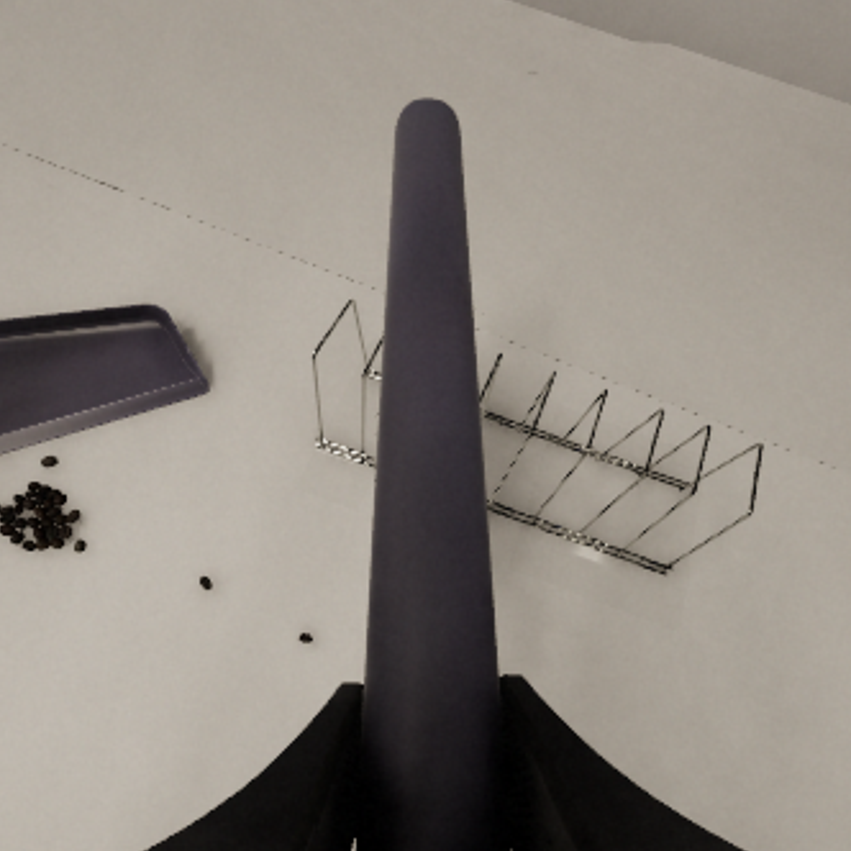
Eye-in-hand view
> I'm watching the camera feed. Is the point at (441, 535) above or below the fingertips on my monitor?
above
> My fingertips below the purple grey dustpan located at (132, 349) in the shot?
yes
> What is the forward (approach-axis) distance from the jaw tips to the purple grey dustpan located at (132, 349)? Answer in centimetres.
33.2
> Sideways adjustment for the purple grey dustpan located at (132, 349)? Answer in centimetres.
left: 25.8
